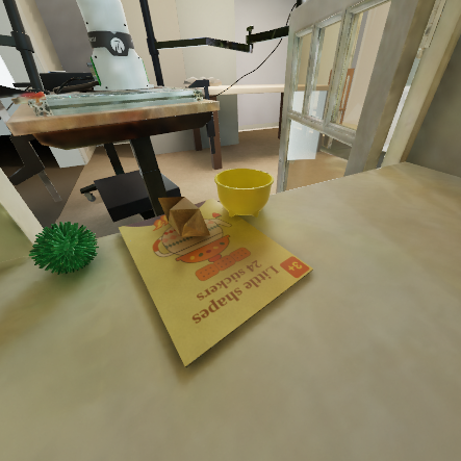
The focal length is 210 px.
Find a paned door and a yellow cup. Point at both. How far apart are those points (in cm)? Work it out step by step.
Paned door: at (329, 137), depth ≈ 50.5 cm
Yellow cup: at (236, 195), depth ≈ 19.0 cm
Gap in the image plane ≈ 27.4 cm
Depth gap = 50.5 − 19.0 = 31.5 cm
Total distance = √(gap in the image plane² + depth gap²) = √(27.4² + 31.5²) = 41.7 cm
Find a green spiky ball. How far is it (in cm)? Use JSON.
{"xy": [71, 252], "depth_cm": 14.7}
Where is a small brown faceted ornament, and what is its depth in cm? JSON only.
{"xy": [190, 222], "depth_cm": 17.2}
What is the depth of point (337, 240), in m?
0.186
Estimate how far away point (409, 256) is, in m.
0.168
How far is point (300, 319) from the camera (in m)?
0.125
